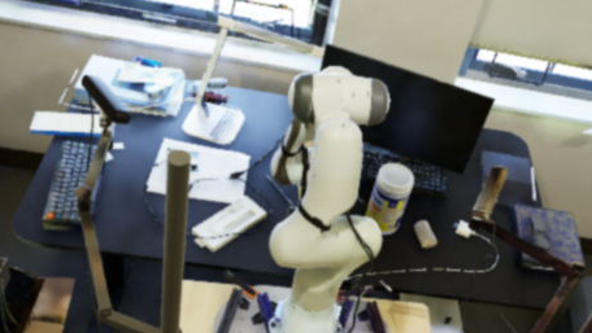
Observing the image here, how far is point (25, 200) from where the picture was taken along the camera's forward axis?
214.9 centimetres

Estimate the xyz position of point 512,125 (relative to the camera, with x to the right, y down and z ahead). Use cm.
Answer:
(84.9, -16.2, 278.7)

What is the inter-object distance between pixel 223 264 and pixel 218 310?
0.178m

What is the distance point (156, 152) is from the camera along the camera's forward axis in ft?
7.720

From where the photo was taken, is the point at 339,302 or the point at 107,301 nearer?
the point at 107,301

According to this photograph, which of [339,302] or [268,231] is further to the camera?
[268,231]

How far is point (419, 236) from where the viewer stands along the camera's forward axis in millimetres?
2205

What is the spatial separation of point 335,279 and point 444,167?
81.5 centimetres

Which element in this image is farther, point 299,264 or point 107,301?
point 299,264

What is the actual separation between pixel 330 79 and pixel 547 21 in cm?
132.7

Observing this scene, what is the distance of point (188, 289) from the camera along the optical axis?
197.2cm

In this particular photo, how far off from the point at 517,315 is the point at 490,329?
0.156 meters

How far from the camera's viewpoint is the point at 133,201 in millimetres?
2197

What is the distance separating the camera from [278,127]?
2515mm

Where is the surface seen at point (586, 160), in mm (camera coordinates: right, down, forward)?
(1184, -24, 2874)

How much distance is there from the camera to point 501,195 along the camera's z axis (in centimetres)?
240.9

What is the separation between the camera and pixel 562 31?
8.345ft
